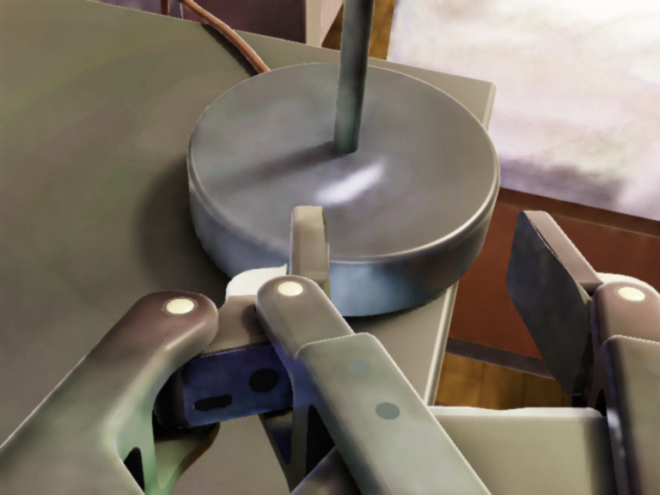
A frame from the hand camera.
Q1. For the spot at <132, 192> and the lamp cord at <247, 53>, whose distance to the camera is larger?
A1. The lamp cord at <247, 53>.

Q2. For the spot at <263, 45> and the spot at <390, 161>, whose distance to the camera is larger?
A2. The spot at <263, 45>.

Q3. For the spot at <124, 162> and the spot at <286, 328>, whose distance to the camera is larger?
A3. The spot at <124, 162>.

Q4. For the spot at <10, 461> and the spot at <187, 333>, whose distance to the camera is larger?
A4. The spot at <187, 333>.

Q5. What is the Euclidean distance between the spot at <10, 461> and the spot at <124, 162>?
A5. About 22.8 cm.

